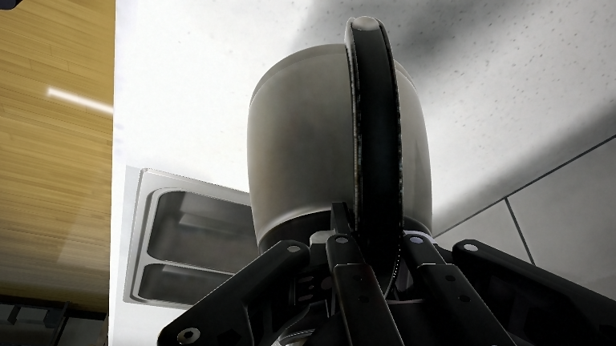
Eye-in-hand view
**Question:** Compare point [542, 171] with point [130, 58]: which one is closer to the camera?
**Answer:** point [130, 58]

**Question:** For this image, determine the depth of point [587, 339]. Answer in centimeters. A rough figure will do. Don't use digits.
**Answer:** eight centimetres

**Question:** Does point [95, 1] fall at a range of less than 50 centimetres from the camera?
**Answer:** no

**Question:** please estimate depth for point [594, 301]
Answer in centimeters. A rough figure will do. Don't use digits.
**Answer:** nine centimetres

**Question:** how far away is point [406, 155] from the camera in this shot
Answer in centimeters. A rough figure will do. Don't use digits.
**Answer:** twenty centimetres

